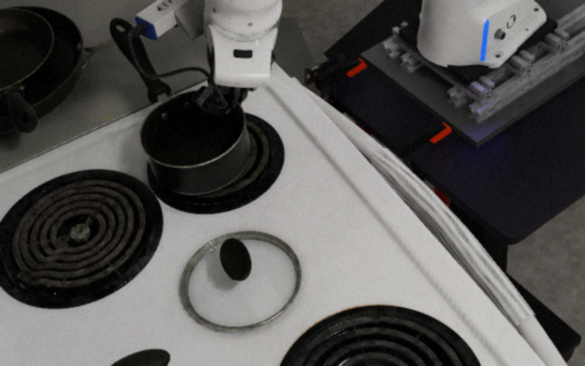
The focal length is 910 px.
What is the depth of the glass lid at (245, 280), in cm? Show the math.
True size ~ 14.9 cm
Edges: (180, 280), (301, 280)
Size in the image = 301 - 180 = 121 px
Depth = focal length * true size / size in the image = 910 * 14.9 / 121 = 112.1 cm
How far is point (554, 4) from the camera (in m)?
1.66
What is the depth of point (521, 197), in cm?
138.9
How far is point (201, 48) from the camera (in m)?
1.42
